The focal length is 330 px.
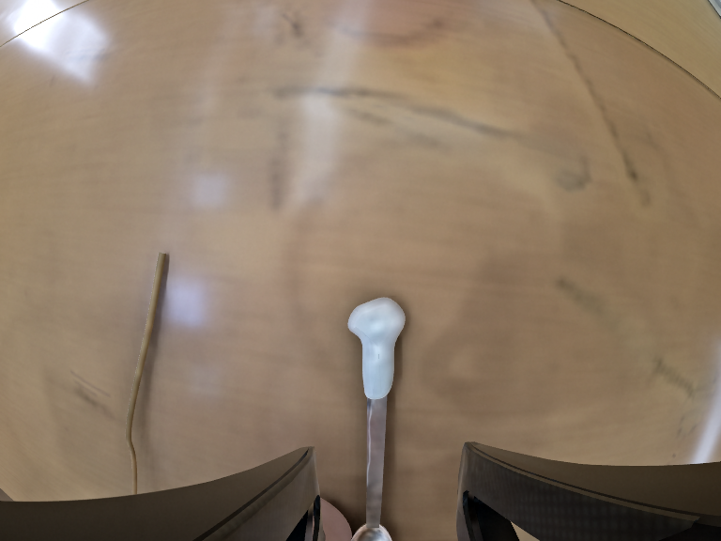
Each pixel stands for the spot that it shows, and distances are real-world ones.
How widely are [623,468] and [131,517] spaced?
54mm

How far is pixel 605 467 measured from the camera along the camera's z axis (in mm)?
30

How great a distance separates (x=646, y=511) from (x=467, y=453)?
0.161 feet

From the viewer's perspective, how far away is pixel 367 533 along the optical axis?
0.419ft

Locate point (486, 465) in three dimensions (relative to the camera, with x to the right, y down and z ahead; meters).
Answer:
(0.022, 0.034, 0.048)

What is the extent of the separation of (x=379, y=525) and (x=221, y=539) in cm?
14.2

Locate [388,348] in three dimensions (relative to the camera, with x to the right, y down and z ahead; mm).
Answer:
(10, 28, 117)

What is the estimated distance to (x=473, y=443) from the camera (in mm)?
64

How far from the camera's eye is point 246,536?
23mm

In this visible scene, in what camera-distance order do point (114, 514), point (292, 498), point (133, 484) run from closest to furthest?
point (114, 514) → point (292, 498) → point (133, 484)

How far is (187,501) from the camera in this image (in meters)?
0.025

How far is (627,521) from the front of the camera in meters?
0.016

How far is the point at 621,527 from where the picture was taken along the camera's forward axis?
0.054ft

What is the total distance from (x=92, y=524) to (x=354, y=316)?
106 mm

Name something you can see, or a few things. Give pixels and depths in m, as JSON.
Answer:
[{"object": "silver spoon", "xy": [381, 312], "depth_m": 0.118}]

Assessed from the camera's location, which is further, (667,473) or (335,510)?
(335,510)

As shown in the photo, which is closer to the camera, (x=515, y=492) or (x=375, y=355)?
(x=515, y=492)

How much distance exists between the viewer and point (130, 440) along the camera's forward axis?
0.119 meters
